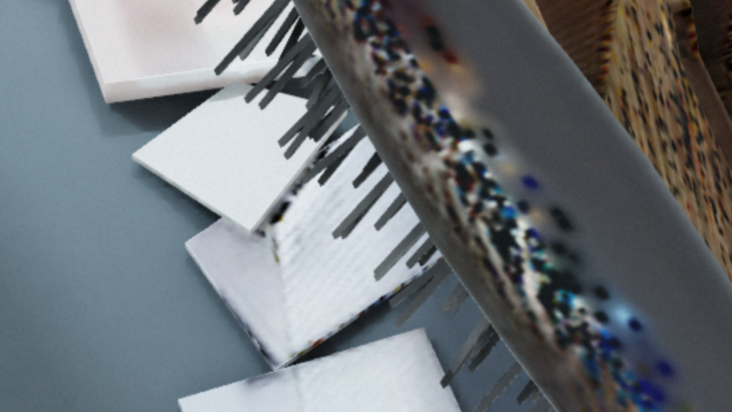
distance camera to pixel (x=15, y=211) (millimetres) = 610
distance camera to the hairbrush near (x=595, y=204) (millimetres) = 502
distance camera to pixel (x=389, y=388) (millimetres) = 595
